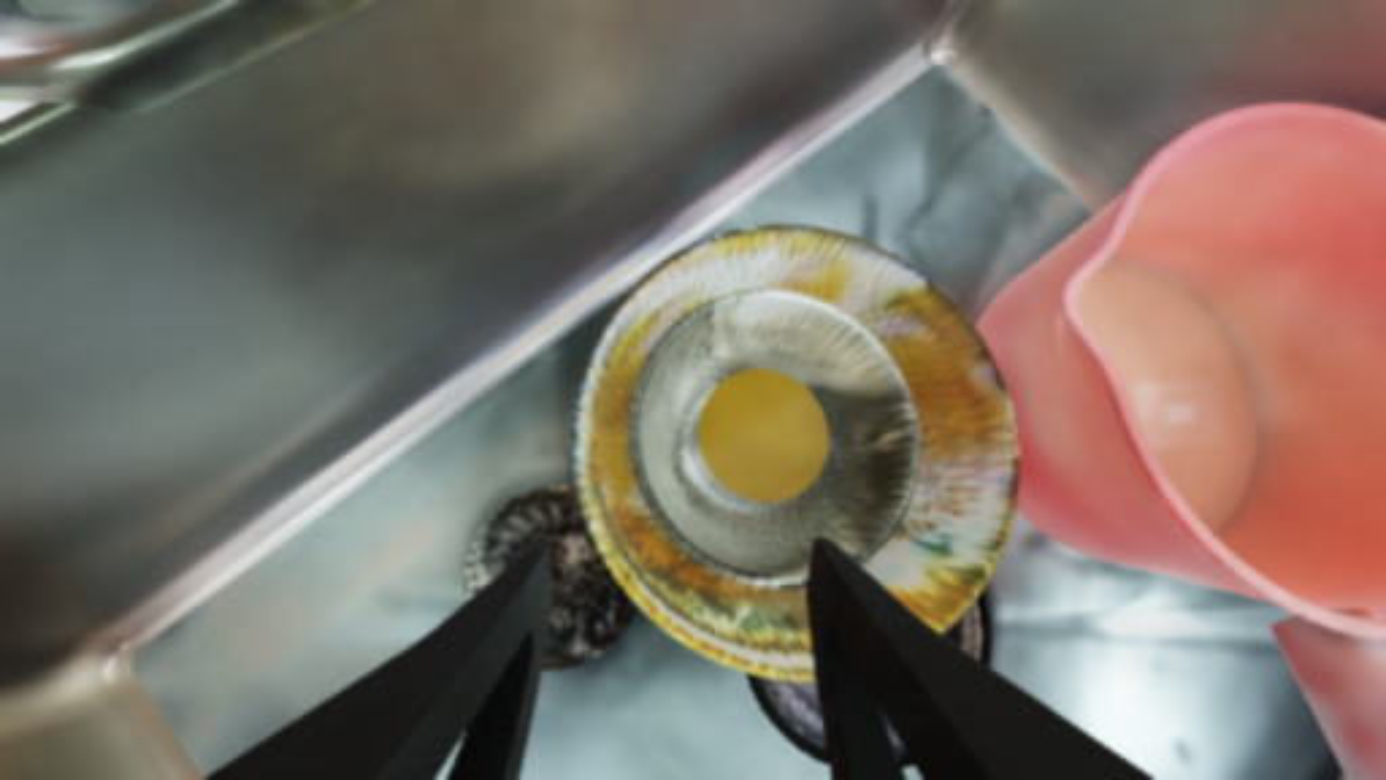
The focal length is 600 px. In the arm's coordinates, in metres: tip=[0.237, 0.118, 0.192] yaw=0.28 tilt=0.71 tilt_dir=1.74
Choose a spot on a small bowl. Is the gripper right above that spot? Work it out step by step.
Small bowl: at (829, 442)
Where the gripper would land: (649, 546)
Gap right in the picture ≈ 0.081 m
Gap up in the picture ≈ 0.047 m
Picture right, in the arm's axes = (cos(yaw), sin(yaw)) = (cos(0.28), sin(0.28)) = (0.961, 0.276)
Picture up, in the arm's axes = (-sin(yaw), cos(yaw)) = (-0.276, 0.961)
Move = gap right × picture right + gap up × picture up = 0.081 × (0.961, 0.276) + 0.047 × (-0.276, 0.961) = (0.065, 0.068) m
Target = tip + move = (0.237, 0.118) + (0.065, 0.068) = (0.302, 0.186) m
Distance to move = √(0.065² + 0.068²) = 0.094 m
Lined up (within 0.02 m)? 0.094 ≥ 0.02, so no
